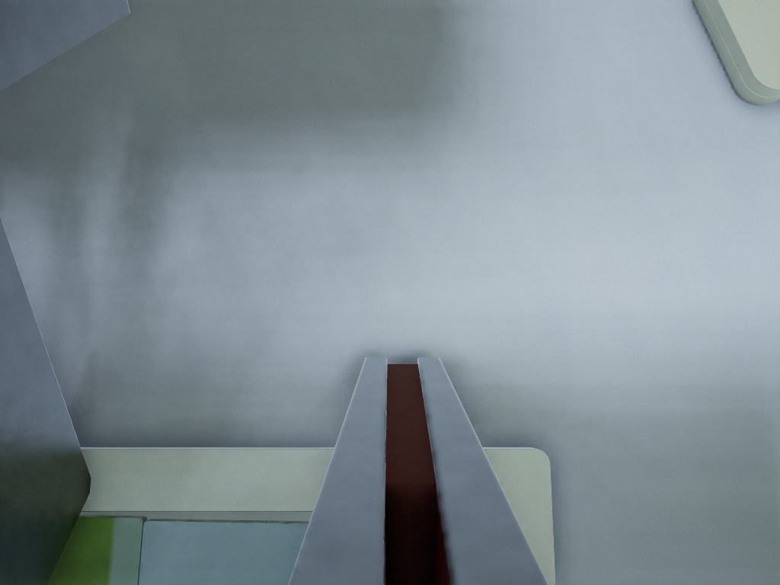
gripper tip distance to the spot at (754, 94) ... 0.090 meters.
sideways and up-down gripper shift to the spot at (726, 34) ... 0.061 meters to the right, 0.067 meters up.
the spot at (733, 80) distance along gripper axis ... 0.029 meters.
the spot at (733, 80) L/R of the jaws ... Right.
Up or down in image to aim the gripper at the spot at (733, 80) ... Up.
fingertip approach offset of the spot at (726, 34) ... 0.028 meters.
